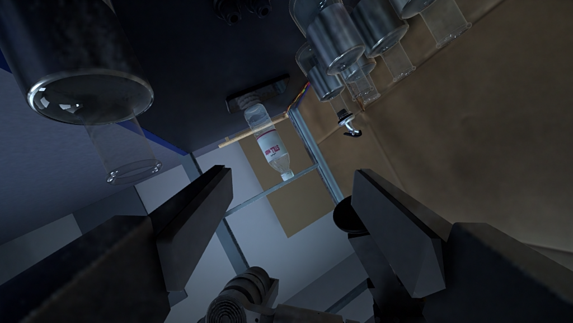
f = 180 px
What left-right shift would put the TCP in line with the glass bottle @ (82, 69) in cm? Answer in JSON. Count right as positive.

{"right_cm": -10.3}

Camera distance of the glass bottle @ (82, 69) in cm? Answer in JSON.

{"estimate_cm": 9.1}

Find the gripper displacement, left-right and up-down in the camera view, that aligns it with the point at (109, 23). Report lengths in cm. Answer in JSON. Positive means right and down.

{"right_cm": -10.8, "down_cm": -7.9}

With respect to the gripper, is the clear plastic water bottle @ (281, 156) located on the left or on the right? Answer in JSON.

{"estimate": "left"}

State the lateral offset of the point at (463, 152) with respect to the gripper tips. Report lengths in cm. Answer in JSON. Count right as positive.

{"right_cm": 25.3}

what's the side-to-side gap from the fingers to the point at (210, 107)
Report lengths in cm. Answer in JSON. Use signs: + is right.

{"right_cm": -16.4}

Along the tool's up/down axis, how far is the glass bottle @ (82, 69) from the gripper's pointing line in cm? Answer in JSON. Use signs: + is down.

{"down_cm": -4.9}

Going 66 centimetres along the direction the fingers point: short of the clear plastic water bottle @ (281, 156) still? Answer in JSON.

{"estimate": false}

